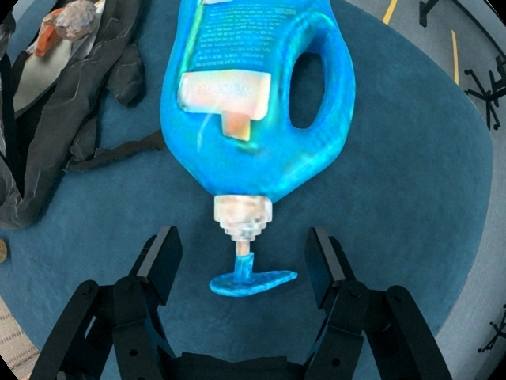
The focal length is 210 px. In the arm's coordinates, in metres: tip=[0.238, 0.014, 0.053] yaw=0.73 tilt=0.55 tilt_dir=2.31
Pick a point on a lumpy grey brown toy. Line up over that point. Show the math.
Lumpy grey brown toy: pixel (79, 32)
Where the gripper would land: (243, 237)
Error right in the picture ≈ -0.212 m
Error up in the picture ≈ 0.226 m
Picture right, in the arm's axes = (cos(yaw), sin(yaw)) = (cos(0.73), sin(0.73)) = (0.745, 0.667)
Picture up, in the arm's axes = (-sin(yaw), cos(yaw)) = (-0.667, 0.745)
Move = error right × picture right + error up × picture up = -0.212 × (0.745, 0.667) + 0.226 × (-0.667, 0.745) = (-0.309, 0.027) m
Target = tip + move = (0.238, 0.014) + (-0.309, 0.027) = (-0.071, 0.041) m
Length of the move = √((-0.309)² + 0.027²) = 0.310 m
Already lined up (within 0.02 m)? 0.310 ≥ 0.02, so no
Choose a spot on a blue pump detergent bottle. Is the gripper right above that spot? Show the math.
Blue pump detergent bottle: pixel (214, 137)
Where the gripper would land: (243, 237)
Error right in the picture ≈ -0.014 m
Error up in the picture ≈ 0.054 m
Picture right, in the arm's axes = (cos(yaw), sin(yaw)) = (cos(0.73), sin(0.73)) = (0.745, 0.667)
Picture up, in the arm's axes = (-sin(yaw), cos(yaw)) = (-0.667, 0.745)
Move = error right × picture right + error up × picture up = -0.014 × (0.745, 0.667) + 0.054 × (-0.667, 0.745) = (-0.046, 0.031) m
Target = tip + move = (0.238, 0.014) + (-0.046, 0.031) = (0.192, 0.045) m
Length of the move = √((-0.046)² + 0.031²) = 0.055 m
Lined up (within 0.02 m)? 0.055 ≥ 0.02, so no
